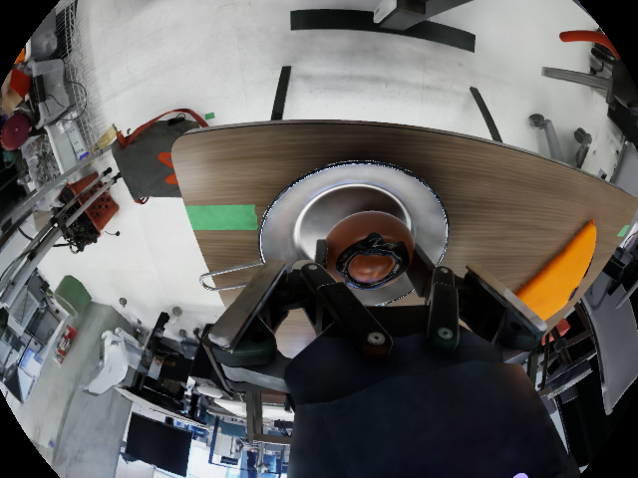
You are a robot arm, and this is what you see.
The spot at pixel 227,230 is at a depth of 7 inches.
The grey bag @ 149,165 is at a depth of 28 inches.
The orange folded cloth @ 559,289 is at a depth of 9 inches.
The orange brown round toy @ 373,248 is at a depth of 6 inches.
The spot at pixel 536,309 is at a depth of 10 inches.
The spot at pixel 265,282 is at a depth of 4 inches.
